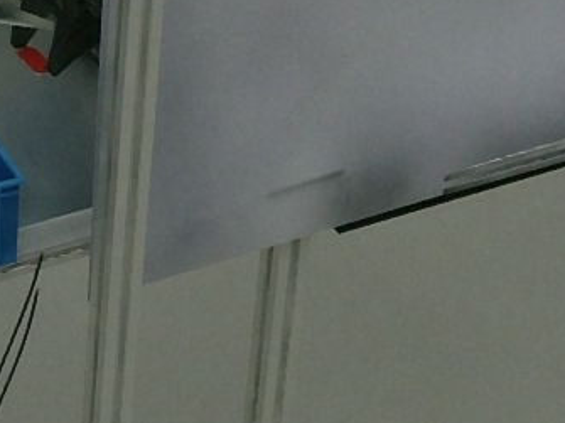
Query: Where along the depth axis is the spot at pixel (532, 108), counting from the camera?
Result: 4.14 m.
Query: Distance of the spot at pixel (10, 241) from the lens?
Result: 3.85 m.
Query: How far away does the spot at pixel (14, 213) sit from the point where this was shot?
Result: 3.83 m.
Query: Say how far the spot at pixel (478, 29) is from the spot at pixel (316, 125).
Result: 0.21 m.
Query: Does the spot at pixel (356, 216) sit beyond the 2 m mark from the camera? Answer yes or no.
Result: Yes.
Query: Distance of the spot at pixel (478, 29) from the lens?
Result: 4.02 m.
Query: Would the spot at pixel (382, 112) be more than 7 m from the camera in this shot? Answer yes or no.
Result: No.
